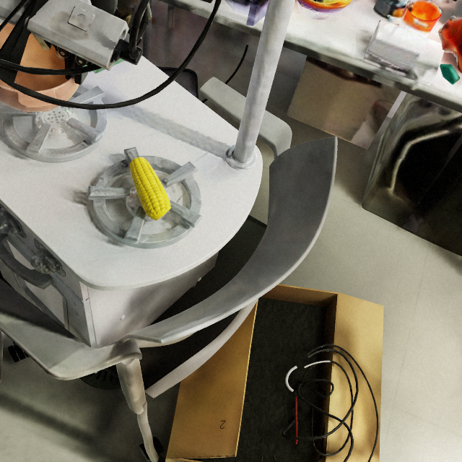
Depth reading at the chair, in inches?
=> roughly 27.9 inches
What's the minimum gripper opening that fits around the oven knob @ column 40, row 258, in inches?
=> roughly 1.2 inches
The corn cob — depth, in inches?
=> roughly 25.3 inches
